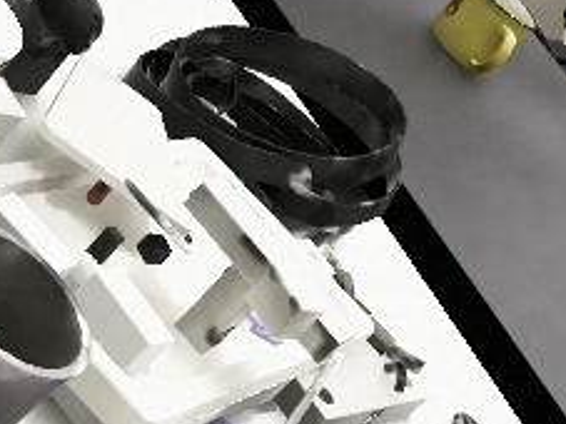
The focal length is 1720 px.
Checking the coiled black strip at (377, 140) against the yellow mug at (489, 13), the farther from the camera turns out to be the yellow mug.
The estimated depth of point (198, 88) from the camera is 1.47 m.
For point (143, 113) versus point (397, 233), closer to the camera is point (143, 113).
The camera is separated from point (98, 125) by 1.15 m.
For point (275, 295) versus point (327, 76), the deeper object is point (327, 76).
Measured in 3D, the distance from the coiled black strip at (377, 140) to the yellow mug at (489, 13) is 0.50 m.
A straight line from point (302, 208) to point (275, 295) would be 0.33 m long.
